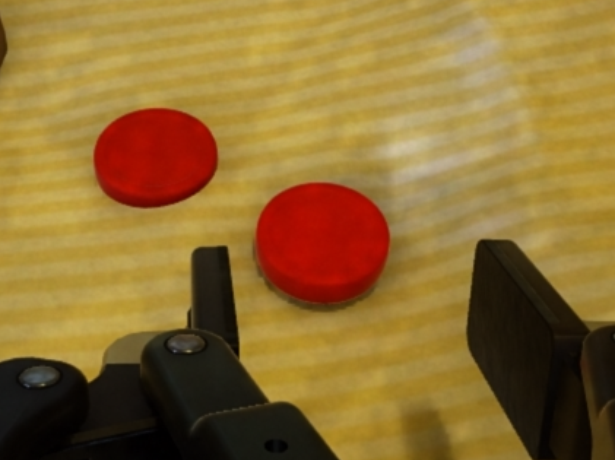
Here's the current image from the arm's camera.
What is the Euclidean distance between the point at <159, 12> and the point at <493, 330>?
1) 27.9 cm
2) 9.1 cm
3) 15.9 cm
3
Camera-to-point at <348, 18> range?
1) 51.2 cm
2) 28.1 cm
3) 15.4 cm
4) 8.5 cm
2
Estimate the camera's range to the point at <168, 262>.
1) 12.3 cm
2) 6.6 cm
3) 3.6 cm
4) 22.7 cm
4
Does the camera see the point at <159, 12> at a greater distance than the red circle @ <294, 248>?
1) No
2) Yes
2
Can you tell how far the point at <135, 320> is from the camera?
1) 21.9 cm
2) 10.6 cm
1
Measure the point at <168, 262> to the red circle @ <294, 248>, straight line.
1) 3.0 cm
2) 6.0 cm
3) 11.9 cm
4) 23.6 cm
1
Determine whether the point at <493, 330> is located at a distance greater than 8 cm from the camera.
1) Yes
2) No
1
